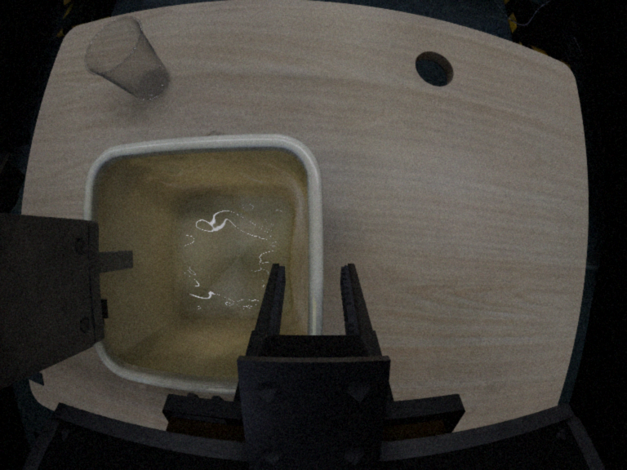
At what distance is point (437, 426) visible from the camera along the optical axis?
7.3cm

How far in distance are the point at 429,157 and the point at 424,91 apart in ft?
0.26

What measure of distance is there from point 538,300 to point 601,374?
1077 mm

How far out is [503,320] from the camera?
1.066 ft

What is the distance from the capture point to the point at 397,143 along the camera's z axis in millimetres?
327

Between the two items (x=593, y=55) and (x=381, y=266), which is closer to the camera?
(x=381, y=266)

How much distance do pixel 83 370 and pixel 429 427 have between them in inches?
17.23

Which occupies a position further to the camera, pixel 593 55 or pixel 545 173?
pixel 593 55

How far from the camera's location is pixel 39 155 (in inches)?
12.77

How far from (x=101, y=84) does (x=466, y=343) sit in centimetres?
56.1

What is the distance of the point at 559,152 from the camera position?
328 millimetres

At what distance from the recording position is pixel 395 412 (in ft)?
0.25

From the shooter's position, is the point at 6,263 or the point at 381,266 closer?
the point at 6,263

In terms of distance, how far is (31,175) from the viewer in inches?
12.75

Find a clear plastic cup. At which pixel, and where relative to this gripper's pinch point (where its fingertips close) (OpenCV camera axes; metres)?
[139,68], offset (-0.174, -0.188, 0.083)

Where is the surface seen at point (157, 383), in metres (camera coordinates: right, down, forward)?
(-0.102, 0.098, 0.176)

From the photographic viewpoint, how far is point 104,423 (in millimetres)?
65

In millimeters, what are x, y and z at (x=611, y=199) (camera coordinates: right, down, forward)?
(1114, -133, 817)
